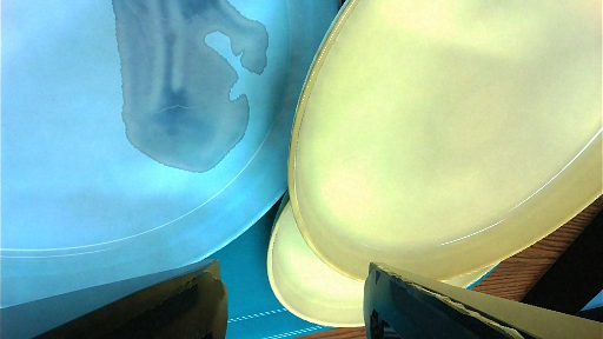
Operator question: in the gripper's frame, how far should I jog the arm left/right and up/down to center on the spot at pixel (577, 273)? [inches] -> right by 10.0 / down by 4.6
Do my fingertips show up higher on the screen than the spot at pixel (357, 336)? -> yes
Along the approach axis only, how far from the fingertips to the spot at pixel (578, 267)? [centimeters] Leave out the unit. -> 20.3
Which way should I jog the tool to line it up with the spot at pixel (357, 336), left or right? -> right
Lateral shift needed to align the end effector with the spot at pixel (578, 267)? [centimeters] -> right by 25.6
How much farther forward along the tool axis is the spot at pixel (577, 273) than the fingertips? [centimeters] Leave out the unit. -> 20.3
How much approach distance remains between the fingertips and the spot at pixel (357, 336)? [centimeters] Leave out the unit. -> 19.2
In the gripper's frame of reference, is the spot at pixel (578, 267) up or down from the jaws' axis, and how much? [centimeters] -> down by 11.2
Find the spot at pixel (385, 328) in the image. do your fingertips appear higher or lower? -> higher
